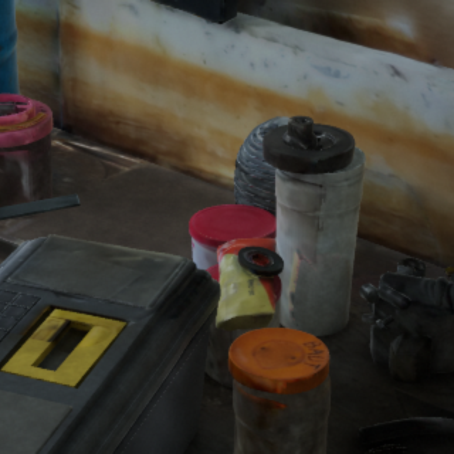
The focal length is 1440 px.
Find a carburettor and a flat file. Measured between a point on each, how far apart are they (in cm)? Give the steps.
Carburettor: pixel (440, 308), depth ≈ 163.2 cm
Flat file: pixel (30, 210), depth ≈ 180.6 cm
Offset in the image plane ≈ 48.7 cm
Depth offset = 180.6 - 163.2 = 17.4 cm
Distance = √(offset in the image plane² + depth offset²) = √(48.7² + 17.4²) = 51.7 cm
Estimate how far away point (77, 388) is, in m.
1.297
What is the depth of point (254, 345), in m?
1.433
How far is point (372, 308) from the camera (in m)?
1.688
